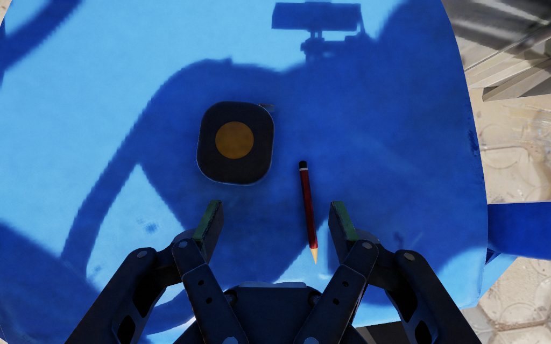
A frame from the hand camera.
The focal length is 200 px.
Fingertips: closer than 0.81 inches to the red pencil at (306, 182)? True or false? False.
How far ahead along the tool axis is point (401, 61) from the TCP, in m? 0.078 meters.
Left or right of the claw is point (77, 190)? Left.
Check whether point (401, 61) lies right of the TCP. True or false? True.
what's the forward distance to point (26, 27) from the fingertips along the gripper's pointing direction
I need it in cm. 6.8 centimeters.
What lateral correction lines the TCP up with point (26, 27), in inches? 8.2 inches left.
